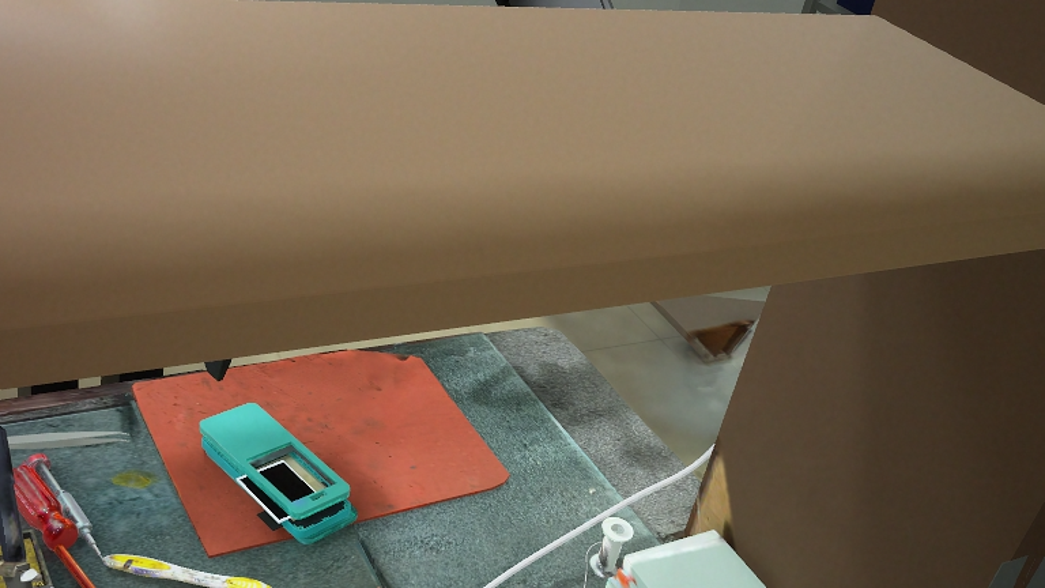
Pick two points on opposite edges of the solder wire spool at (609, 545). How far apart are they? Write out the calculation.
Physical size ~ 4.6 cm
Opposite edges: (598, 575), (621, 519)
Apparent size = sqrt((621 - 598)**2 + (575 - 519)**2) = 61 px
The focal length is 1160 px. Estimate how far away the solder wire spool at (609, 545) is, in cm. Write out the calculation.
Depth = focal length * physical size / apparent size = 1160 * 4.6 / 61 = 87.5 cm
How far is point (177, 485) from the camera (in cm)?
84.1
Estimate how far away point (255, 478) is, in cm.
82.9
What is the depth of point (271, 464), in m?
0.853
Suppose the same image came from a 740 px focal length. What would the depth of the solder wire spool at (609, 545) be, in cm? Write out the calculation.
Depth = focal length * physical size / apparent size = 740 * 4.6 / 61 = 55.8 cm
